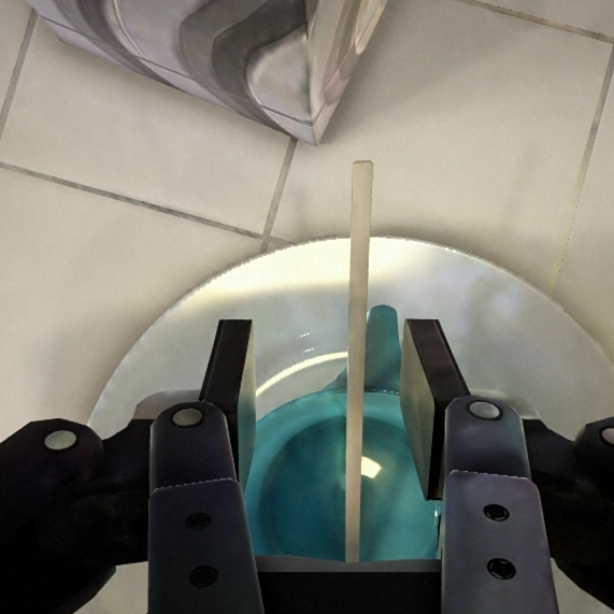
Question: Distance, the thin beige stick at 353,523 to the spot at 542,409? Round it.
Answer: Approximately 3 inches

Question: Distance, the spot at 369,165 to the spot at 274,595? Round it.
Answer: Approximately 4 inches

Question: Distance, the spot at 156,422 to the spot at 427,536? Round it.
Answer: Approximately 7 inches

Question: Distance, the spot at 504,469 to the spot at 291,254? Round it.
Answer: Approximately 6 inches

Question: What's the camera's distance to the thin beige stick at 353,523? Round it.
Answer: Approximately 9 inches

Question: Along the viewing direction, how far away is the spot at 542,409? Round it.
Answer: Approximately 10 inches

Question: What's the z-distance of the spot at 427,536 from the camera? Round it.
Answer: Approximately 10 inches

